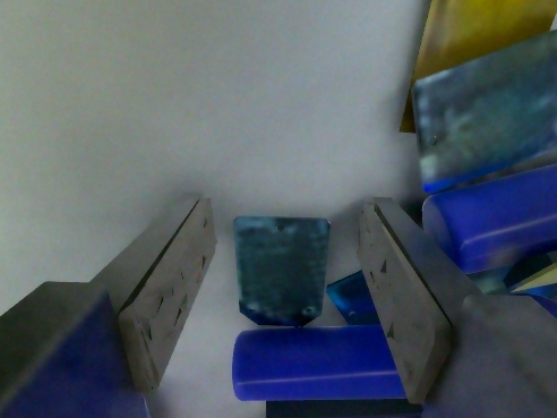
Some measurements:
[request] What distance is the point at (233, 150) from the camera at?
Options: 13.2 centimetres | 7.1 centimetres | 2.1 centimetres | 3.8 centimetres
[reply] 7.1 centimetres
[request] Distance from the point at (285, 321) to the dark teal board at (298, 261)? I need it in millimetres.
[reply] 22 millimetres
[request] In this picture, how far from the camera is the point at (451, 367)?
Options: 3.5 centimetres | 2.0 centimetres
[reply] 3.5 centimetres
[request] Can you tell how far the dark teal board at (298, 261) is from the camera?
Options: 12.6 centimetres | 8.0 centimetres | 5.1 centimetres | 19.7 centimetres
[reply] 8.0 centimetres
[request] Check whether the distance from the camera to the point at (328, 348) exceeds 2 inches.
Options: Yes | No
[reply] Yes
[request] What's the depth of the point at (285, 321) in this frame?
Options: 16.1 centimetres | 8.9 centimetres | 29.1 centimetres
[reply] 8.9 centimetres
